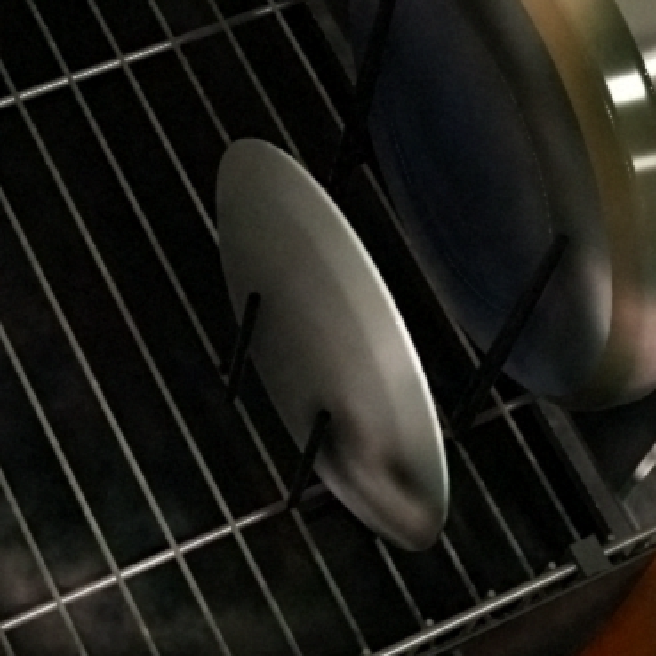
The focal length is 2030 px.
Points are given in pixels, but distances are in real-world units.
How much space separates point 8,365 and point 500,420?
21.0 centimetres

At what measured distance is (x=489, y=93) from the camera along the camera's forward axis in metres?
0.674

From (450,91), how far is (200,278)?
21.1 cm

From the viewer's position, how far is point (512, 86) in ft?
2.129

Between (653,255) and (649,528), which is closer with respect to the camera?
(653,255)

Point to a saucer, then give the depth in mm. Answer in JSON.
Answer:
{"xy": [342, 328], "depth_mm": 665}

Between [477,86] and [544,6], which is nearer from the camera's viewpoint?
[544,6]

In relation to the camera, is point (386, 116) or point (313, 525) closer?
point (386, 116)

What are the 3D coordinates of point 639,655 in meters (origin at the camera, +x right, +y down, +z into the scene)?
(0.107, 0.112, 0.699)

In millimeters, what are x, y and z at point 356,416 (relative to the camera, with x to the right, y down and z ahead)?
(10, 30, 681)

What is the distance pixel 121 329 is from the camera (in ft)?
2.836

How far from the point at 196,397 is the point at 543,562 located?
160mm

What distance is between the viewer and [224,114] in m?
0.917

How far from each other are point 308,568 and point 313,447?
123mm

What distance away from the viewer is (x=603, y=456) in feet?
2.595

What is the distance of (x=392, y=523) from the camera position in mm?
711

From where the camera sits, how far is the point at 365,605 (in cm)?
82.8

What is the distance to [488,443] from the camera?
0.866m
